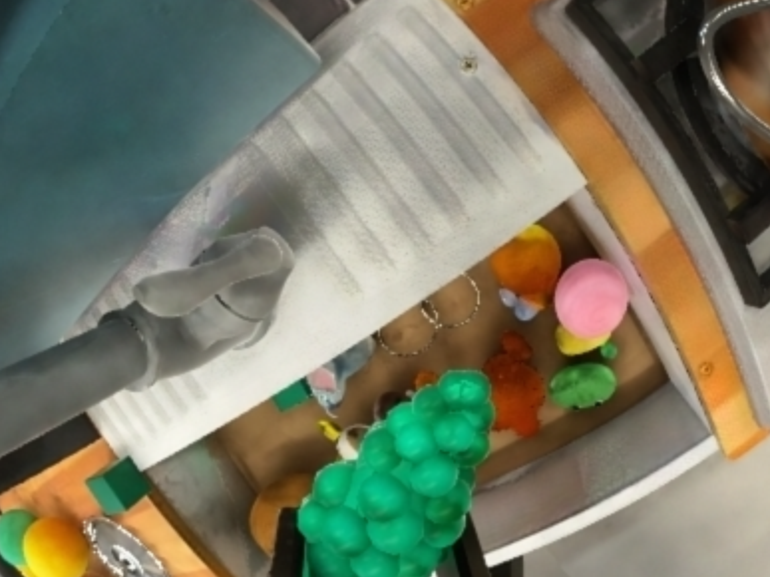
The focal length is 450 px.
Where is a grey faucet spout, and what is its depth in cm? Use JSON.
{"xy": [88, 369], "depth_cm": 11.7}
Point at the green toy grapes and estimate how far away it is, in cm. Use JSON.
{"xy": [353, 552], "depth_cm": 8.4}
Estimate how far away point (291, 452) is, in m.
0.333
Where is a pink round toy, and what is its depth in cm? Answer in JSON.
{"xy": [599, 293], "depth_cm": 19.6}
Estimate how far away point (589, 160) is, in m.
0.155
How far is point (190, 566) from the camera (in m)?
0.271
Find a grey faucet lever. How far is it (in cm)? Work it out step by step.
Pixel: (227, 309)
Endpoints: (201, 253), (242, 332)
Apparent size = √((242 − 201)² + (332 − 253)²) = 89 px
Real size ≈ 3.0 cm
Distance from the camera = focal length × real size ÷ apparent size = 450 × 3.0 ÷ 89 = 15.2 cm
